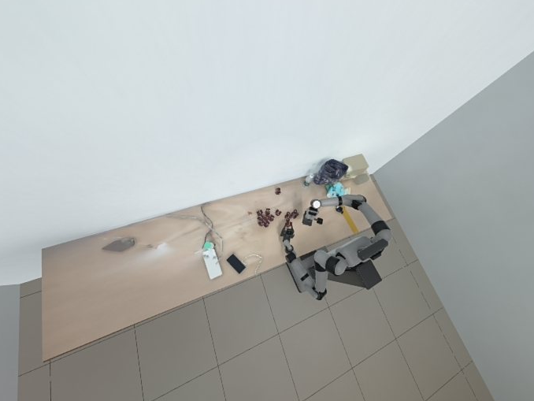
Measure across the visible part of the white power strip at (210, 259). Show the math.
Actual span: about 19.7 cm
Opposite edges: (207, 250), (216, 276)
Span in the image = sqrt((216 - 207)^2 + (276 - 250)^2) = 28 px
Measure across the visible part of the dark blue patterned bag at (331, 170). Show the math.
Actual span: about 31.0 cm
Opposite edges: (318, 185), (341, 161)
Span in the image = sqrt((341 - 318)^2 + (185 - 161)^2) = 33 px
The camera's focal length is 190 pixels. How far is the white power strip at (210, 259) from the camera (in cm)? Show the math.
Depth = focal length * actual span / span in the image = 190 * 19.7 / 28 = 133.7 cm
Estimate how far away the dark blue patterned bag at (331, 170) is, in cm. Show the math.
Depth = focal length * actual span / span in the image = 190 * 31.0 / 33 = 178.5 cm
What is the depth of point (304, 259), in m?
2.022
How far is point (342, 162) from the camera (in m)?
1.585
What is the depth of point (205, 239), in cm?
141.1
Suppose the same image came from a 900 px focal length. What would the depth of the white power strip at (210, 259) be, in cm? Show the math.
Depth = focal length * actual span / span in the image = 900 * 19.7 / 28 = 633.2 cm
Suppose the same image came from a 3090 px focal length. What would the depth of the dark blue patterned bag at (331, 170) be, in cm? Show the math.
Depth = focal length * actual span / span in the image = 3090 * 31.0 / 33 = 2902.7 cm
